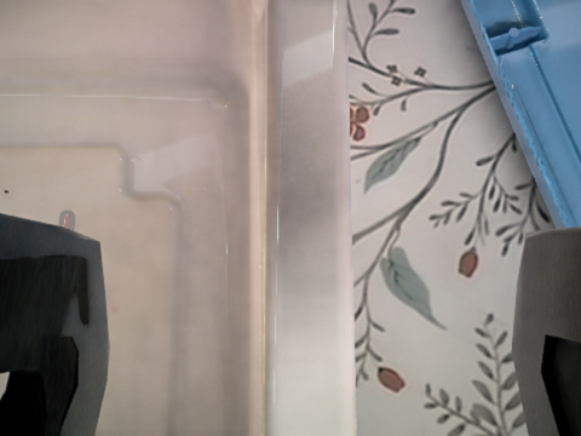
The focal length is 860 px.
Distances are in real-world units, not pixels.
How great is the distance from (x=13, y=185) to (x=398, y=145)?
0.464ft

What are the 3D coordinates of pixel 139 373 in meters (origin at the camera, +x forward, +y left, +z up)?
(0.289, 0.051, -0.053)

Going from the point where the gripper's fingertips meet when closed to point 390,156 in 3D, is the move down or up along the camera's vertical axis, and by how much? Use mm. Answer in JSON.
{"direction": "up", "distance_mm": 31}

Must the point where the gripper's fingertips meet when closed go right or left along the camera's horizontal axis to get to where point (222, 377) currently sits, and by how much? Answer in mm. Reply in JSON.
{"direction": "left", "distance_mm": 25}

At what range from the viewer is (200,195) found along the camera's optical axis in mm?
311

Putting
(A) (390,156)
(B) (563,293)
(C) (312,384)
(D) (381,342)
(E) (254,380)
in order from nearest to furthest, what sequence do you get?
(B) (563,293)
(C) (312,384)
(E) (254,380)
(D) (381,342)
(A) (390,156)

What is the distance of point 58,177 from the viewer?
31.1 cm

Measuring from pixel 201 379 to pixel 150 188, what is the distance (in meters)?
0.072

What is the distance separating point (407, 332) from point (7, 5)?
17.5 cm

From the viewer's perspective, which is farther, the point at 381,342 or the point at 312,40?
the point at 381,342

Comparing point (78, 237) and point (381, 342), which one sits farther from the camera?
point (381, 342)

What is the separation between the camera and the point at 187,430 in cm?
28.6

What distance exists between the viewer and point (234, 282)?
299 mm

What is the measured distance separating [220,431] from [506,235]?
0.122 m

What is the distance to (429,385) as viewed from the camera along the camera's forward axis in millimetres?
291

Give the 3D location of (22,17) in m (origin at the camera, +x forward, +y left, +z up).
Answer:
(0.292, 0.091, 0.068)

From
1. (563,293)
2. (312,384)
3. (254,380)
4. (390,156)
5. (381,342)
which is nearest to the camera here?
(563,293)

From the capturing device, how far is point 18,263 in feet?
0.198

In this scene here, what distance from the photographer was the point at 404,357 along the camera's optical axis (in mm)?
294

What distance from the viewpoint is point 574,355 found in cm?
7.3

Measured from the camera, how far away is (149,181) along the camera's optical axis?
1.026 ft

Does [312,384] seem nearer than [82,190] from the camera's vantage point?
Yes

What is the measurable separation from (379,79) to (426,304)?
0.291ft

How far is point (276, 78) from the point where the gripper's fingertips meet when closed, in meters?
0.054

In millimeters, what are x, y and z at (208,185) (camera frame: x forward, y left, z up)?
(312, 30, 12)

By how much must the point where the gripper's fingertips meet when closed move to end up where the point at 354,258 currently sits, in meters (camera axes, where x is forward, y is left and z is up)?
(0.215, -0.020, -0.006)
